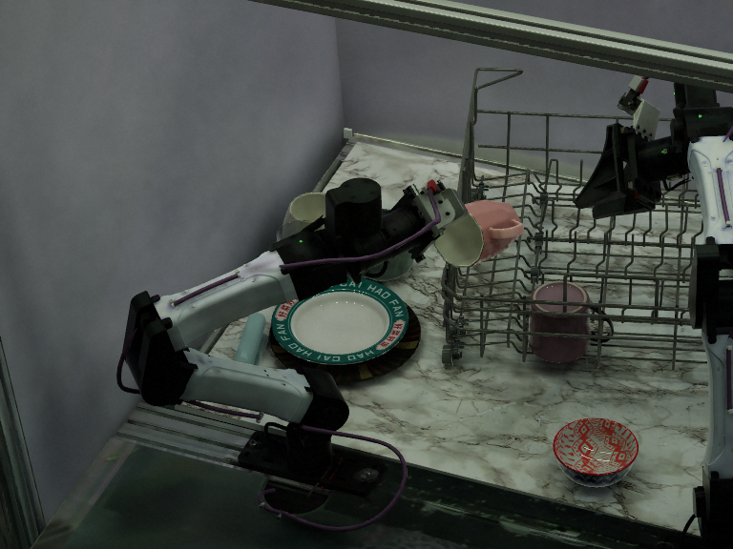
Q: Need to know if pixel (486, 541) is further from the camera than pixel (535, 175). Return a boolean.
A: False
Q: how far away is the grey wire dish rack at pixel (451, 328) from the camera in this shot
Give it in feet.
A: 12.7 feet
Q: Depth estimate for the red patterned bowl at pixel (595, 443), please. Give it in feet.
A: 12.0 feet
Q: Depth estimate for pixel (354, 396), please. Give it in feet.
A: 12.5 feet
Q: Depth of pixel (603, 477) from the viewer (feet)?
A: 11.7 feet
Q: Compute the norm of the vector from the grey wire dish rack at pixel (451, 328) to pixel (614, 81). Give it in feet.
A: 1.7 feet
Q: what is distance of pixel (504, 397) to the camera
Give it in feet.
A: 12.4 feet
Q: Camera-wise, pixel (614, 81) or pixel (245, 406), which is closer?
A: Pixel (245, 406)
